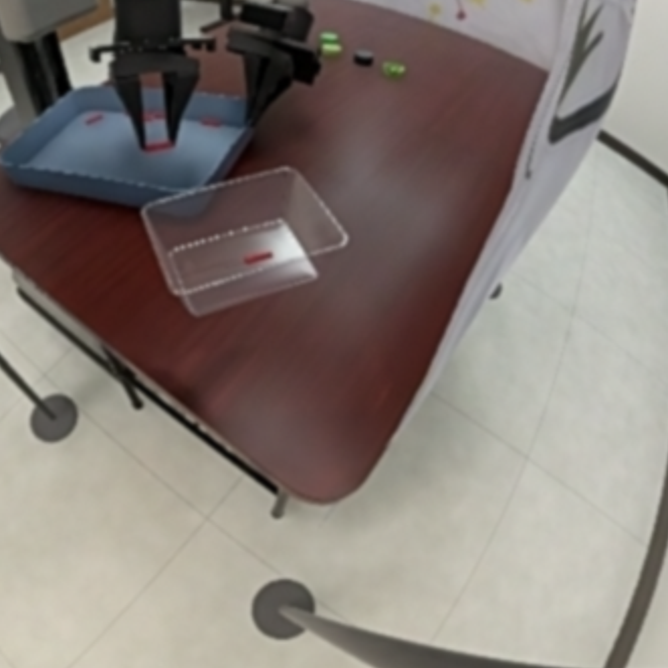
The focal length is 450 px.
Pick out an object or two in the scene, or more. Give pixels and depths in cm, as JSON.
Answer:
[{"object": "clear plastic container", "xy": [216, 229], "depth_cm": 39.4}]

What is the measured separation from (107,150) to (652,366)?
70.06 inches

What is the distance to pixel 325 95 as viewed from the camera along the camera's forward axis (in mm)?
576

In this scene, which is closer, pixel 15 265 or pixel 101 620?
pixel 15 265

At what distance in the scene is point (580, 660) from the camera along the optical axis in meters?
0.861

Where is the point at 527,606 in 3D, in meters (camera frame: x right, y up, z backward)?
(0.528, -0.650, -0.930)

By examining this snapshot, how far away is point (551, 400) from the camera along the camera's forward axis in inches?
49.49

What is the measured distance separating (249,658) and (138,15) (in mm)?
1073

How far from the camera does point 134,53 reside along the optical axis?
27.9 centimetres

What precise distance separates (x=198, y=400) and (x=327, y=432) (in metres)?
0.096

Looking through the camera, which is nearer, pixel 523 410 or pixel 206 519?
pixel 206 519

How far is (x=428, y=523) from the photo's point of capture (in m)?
1.012

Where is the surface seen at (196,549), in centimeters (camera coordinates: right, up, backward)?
(-28.3, -48.2, -88.7)

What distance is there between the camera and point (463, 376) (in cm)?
124.9

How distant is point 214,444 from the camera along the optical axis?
83.1cm

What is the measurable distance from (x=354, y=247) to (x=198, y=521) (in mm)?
780

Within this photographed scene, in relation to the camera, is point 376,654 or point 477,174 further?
point 477,174

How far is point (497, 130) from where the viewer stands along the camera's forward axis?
1.961 feet
